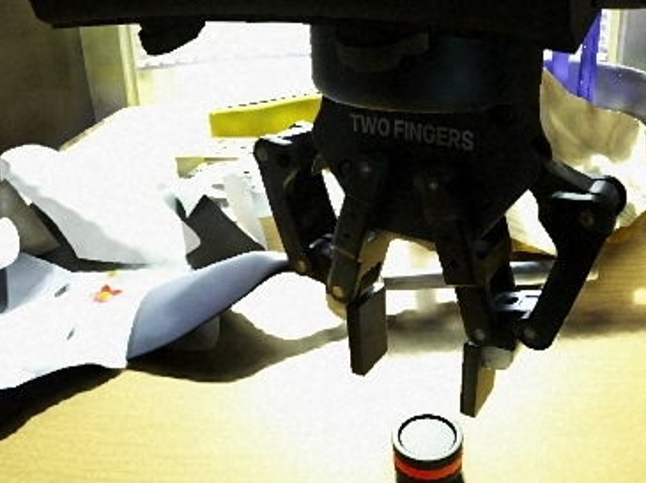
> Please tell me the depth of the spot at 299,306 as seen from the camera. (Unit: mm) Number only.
385
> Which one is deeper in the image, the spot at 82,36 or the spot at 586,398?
spot at 82,36
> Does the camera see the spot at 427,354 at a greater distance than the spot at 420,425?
Yes
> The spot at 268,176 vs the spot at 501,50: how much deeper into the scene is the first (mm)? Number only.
79
